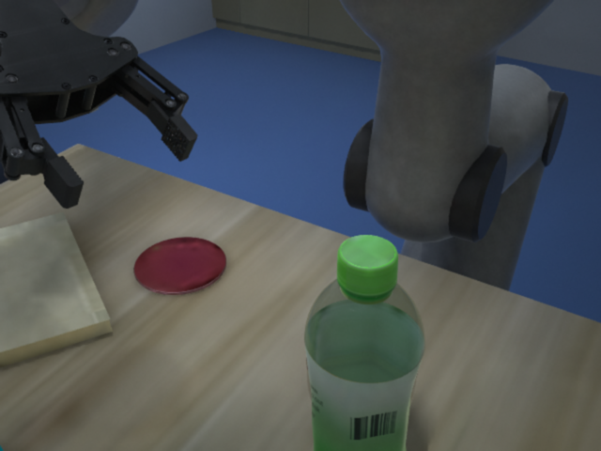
**Which one is closer up, the spot at pixel <7, 18> or the spot at pixel <45, 252>?**
The spot at pixel <7, 18>

**Give me the depth of the red round coaster at <162, 270>.**
Approximately 65.2 centimeters

**Less than 110 centimeters between the lens and the spot at pixel <413, 146>? Reply YES or NO.**
YES

**How far back from the lens is the spot at pixel <7, 247>?**
Approximately 66.3 centimeters

**How far away does the spot at pixel <463, 181> sit from the point where this was shot?**
Approximately 66.8 centimeters

